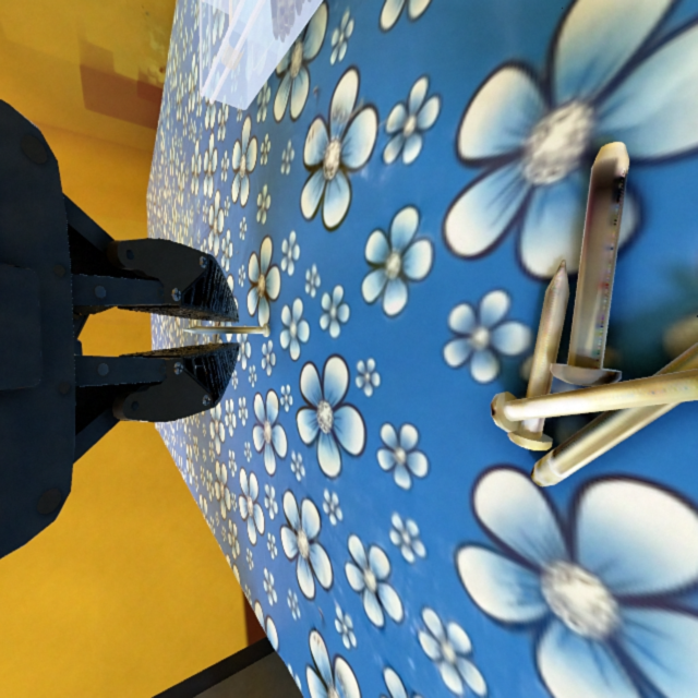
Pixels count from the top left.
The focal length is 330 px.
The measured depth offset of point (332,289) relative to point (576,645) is 8.0 cm.
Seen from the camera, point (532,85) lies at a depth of 7.8 cm.
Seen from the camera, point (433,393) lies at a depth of 10.5 cm.
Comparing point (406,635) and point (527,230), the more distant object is point (406,635).
